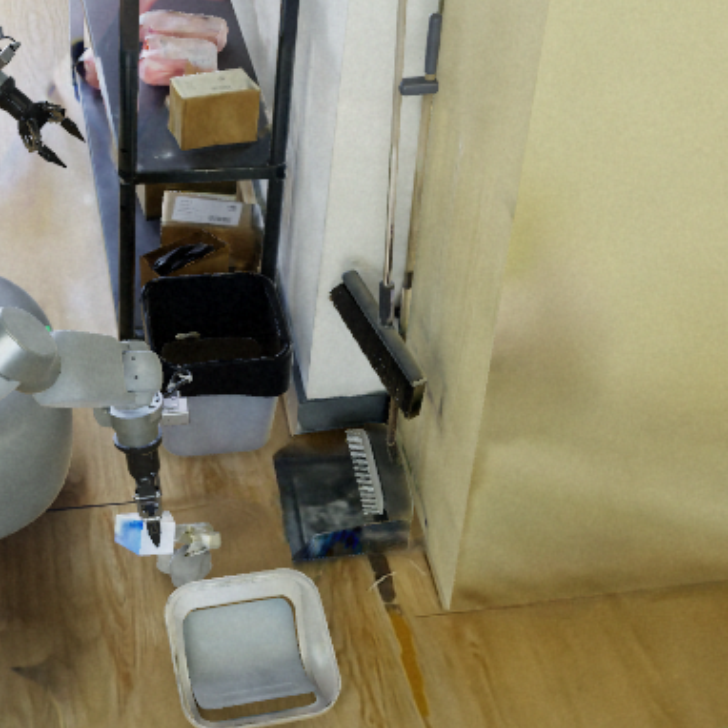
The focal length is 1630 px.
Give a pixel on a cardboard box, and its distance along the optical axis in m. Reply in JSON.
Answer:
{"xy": [225, 115], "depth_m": 2.843}

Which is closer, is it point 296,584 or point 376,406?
point 296,584

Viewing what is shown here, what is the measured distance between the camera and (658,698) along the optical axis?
8.527 feet

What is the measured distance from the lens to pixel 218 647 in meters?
2.57

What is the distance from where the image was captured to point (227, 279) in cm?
294.5

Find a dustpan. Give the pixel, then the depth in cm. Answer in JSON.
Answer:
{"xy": [349, 469], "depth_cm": 292.3}

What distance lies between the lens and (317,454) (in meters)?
2.94

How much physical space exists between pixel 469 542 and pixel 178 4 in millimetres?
1320

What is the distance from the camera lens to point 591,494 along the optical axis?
2584 millimetres

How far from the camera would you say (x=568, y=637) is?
267.8 cm

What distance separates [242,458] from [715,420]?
0.86 m

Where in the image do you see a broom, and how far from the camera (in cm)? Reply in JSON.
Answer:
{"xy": [404, 391], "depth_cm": 258.5}

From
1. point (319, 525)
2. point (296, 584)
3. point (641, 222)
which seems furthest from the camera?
point (319, 525)

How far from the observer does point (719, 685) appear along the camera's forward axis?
2631 millimetres

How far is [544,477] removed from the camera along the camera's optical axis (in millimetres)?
2532

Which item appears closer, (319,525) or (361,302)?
(361,302)

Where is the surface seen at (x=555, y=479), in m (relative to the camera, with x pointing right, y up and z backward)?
(0.298, -0.179, -2.541)

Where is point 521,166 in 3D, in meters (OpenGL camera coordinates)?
(0.205, 0.258, -2.123)

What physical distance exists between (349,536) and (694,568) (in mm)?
587

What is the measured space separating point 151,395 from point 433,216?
54.6 centimetres
